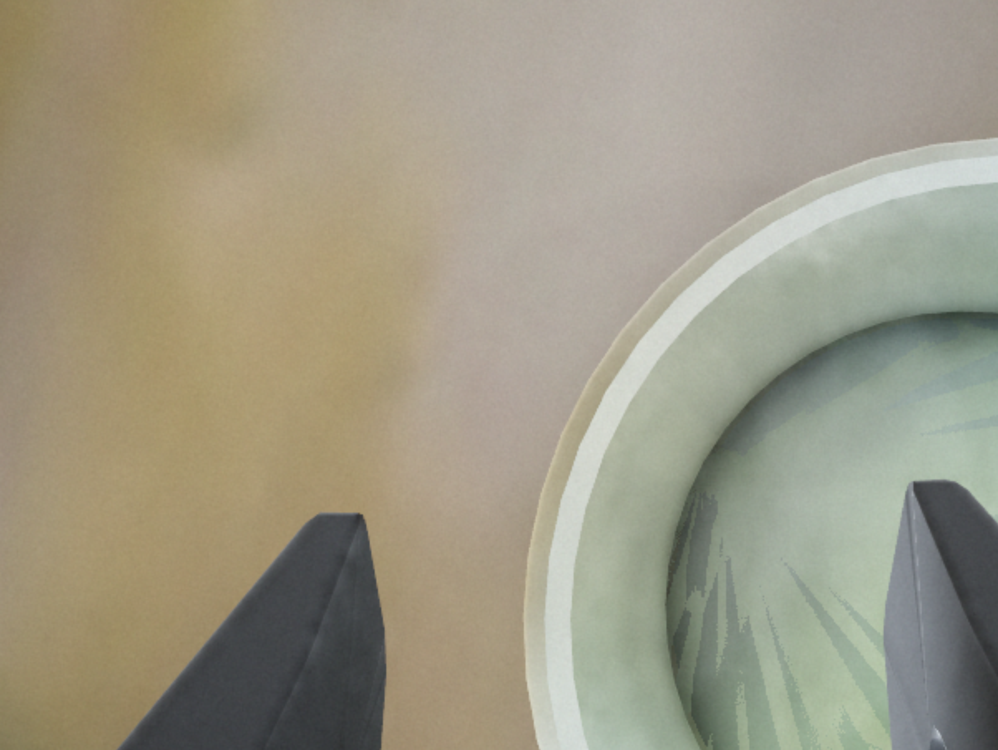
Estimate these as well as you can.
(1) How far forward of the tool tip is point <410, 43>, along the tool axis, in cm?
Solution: 19.8 cm
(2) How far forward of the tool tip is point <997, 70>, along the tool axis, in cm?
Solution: 17.8 cm
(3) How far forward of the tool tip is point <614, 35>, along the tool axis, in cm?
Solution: 19.3 cm
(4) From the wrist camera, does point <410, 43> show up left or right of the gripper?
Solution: left
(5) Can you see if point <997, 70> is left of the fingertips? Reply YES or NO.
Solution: NO
